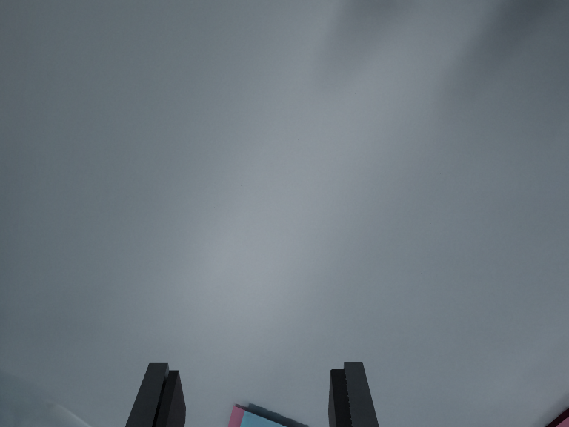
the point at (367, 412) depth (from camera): 0.107 meters.
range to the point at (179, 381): 0.117 meters.
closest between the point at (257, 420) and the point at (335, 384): The point at (335, 384).
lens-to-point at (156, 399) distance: 0.110 meters.
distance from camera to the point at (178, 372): 0.116 meters.
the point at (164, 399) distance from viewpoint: 0.110 meters.
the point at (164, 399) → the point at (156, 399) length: 0.002 meters.
